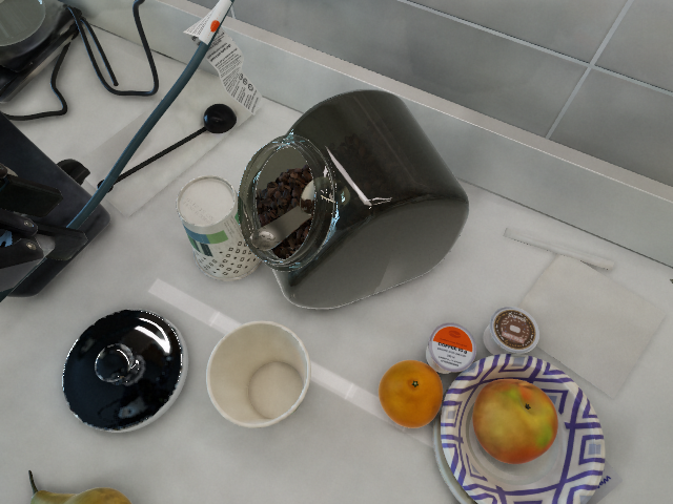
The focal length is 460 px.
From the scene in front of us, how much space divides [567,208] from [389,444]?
1.116 ft

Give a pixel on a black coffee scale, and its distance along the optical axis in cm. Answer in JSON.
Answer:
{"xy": [40, 46], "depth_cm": 67.1}

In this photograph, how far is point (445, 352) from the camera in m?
0.464

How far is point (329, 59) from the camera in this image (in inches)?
21.79

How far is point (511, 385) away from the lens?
447 millimetres

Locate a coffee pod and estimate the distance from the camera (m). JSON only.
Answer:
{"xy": [521, 328], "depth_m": 0.472}

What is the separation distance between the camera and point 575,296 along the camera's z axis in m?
0.531

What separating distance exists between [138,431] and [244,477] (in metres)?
0.122

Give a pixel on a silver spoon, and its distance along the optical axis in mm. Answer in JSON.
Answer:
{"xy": [270, 231], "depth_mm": 446}

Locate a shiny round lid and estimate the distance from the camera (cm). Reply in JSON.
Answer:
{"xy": [148, 350], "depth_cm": 49.7}

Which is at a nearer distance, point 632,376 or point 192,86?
point 632,376

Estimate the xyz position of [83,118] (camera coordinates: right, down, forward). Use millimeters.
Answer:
(-357, -189, 653)

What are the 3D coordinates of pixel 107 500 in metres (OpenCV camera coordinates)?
(-0.204, 0.221, 0.412)

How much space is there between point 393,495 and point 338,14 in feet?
1.638

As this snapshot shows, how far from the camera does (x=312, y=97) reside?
0.609 meters

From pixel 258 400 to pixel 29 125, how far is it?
509 mm

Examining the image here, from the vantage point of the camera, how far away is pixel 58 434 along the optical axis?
48.2 centimetres

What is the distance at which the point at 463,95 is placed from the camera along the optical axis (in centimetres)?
50.7

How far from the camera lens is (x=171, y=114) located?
65.1 centimetres

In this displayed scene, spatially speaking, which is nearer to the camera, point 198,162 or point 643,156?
point 643,156

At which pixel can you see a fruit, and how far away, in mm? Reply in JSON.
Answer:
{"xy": [514, 408], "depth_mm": 423}

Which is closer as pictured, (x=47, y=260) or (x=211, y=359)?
(x=211, y=359)
